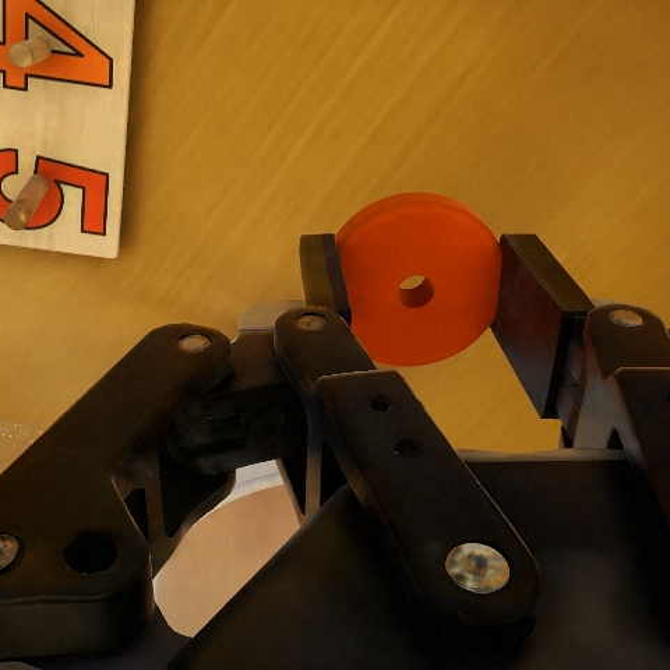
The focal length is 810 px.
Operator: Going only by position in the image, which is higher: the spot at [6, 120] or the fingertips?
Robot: the spot at [6, 120]
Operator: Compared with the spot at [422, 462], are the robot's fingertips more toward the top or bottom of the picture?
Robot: top
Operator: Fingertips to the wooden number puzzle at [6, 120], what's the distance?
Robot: 5.6 inches
